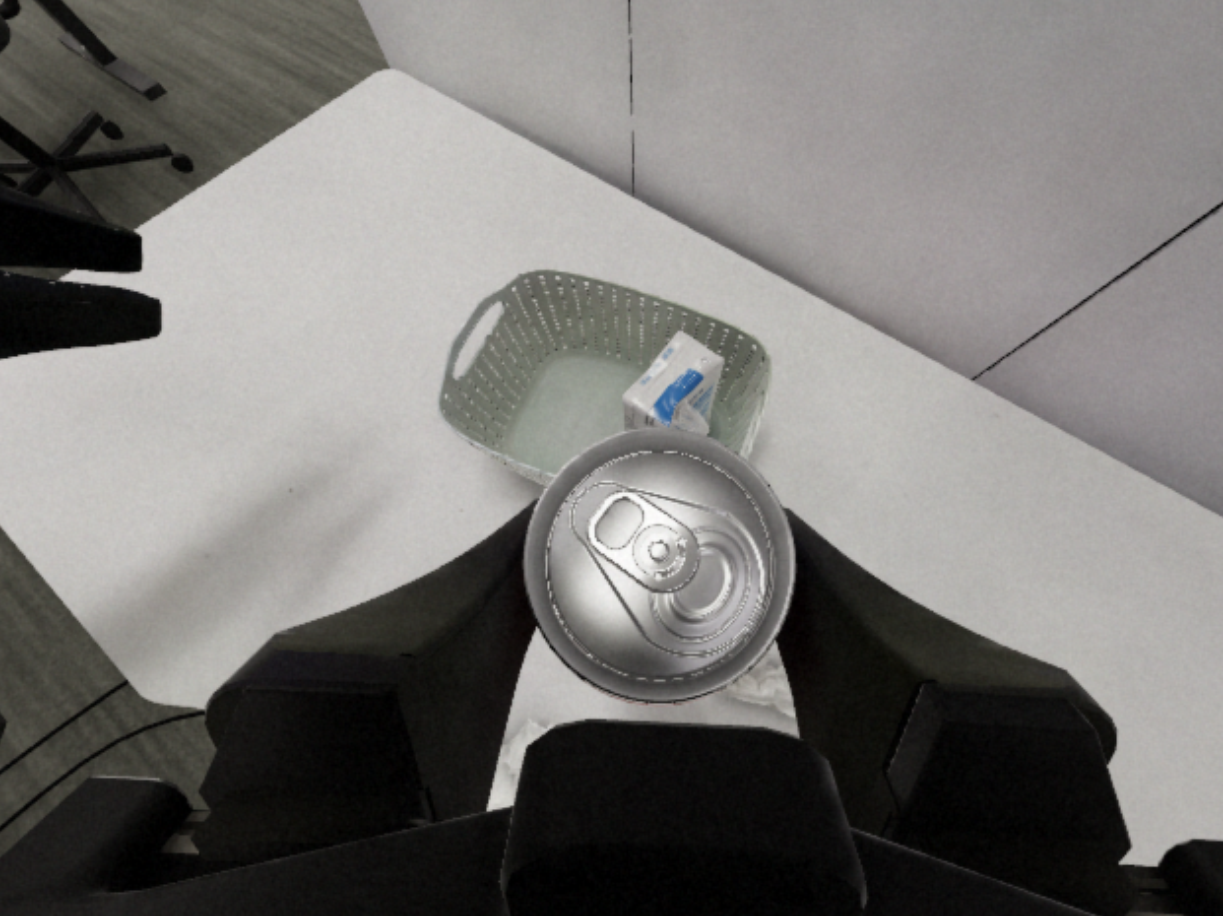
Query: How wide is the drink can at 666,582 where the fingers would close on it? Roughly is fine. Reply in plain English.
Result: Around 5 centimeters across.
